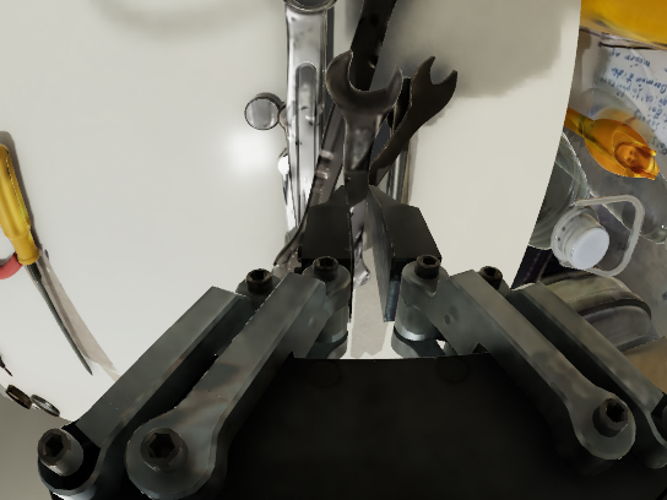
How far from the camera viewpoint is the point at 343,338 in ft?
0.247

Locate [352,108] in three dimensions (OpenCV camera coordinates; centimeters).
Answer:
(0.6, -4.1, 9.2)

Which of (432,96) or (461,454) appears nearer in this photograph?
(461,454)

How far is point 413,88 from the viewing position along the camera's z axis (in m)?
0.119

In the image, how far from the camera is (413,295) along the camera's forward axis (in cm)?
6.6

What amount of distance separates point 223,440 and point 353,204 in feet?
0.331

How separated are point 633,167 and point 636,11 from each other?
0.582ft

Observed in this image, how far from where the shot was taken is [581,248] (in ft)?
0.674

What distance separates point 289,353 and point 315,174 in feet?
0.335

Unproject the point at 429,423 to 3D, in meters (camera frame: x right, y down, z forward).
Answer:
(0.013, 0.023, 0.039)

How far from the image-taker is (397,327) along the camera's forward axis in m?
0.075

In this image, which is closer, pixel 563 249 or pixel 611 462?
pixel 611 462

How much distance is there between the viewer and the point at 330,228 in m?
0.086

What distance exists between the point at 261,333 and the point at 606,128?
324 mm

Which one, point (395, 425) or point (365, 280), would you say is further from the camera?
point (365, 280)

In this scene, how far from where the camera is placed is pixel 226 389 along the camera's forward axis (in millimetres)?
37

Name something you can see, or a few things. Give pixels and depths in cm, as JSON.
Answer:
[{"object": "large open spanner", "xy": [357, 161], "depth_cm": 10.8}]

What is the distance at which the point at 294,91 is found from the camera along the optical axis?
0.403 ft
